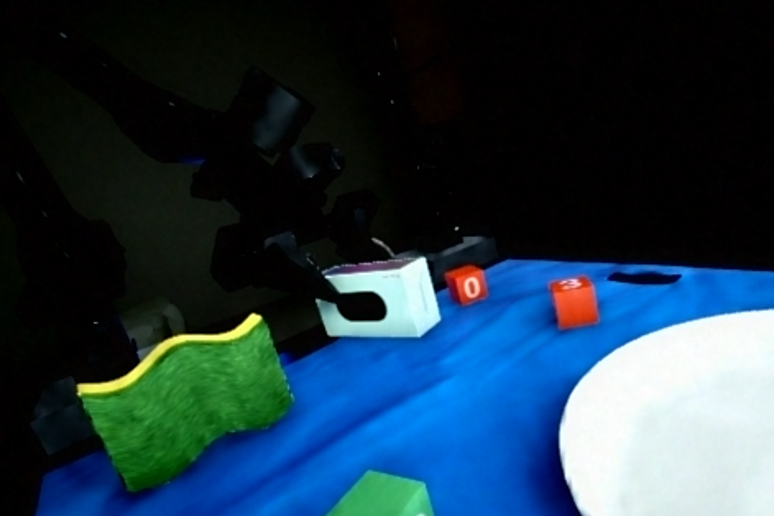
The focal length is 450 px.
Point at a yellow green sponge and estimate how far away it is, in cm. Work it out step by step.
Position in the image: (209, 393)
Edges: (163, 341), (212, 440)
Span in pixels = √((212 - 163)² + (440 - 341)²) = 110 px
True span ≈ 6.9 cm
Distance from the camera = focal length × true span / span in pixels = 450 × 6.9 / 110 = 28.2 cm
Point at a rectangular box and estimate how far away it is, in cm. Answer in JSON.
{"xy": [408, 288], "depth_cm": 38.5}
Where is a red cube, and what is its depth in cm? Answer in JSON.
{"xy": [457, 283], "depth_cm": 44.3}
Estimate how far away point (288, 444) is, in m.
0.279
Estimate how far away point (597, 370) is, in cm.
22.3
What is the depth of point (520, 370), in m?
0.299
